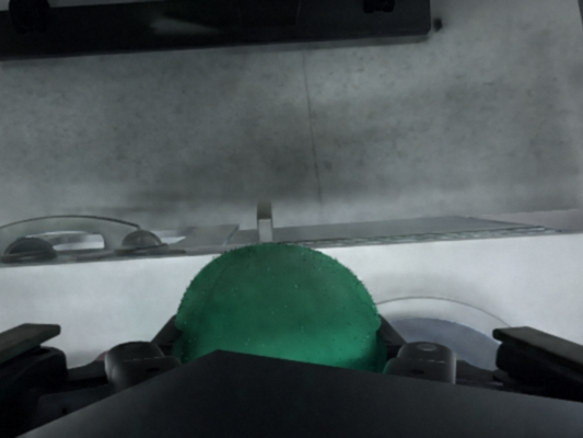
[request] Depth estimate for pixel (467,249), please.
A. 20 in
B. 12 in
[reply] B
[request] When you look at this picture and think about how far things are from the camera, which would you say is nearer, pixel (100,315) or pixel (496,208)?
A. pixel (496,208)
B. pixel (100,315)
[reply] B
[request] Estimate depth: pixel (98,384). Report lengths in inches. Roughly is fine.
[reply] 4 in.
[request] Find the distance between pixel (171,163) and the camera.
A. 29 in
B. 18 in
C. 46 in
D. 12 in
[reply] A
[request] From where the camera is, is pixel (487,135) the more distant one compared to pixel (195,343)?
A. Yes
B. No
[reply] A
